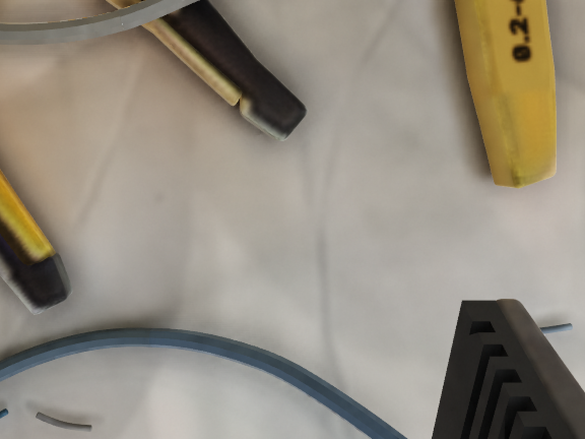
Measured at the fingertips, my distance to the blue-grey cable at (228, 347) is 0.08 metres.
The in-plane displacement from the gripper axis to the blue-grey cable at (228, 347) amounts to 0.01 metres right and 0.05 metres down.
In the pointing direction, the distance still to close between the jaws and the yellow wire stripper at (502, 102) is 0.08 metres.
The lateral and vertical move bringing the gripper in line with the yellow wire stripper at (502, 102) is 0.08 metres right and 0.00 metres up.
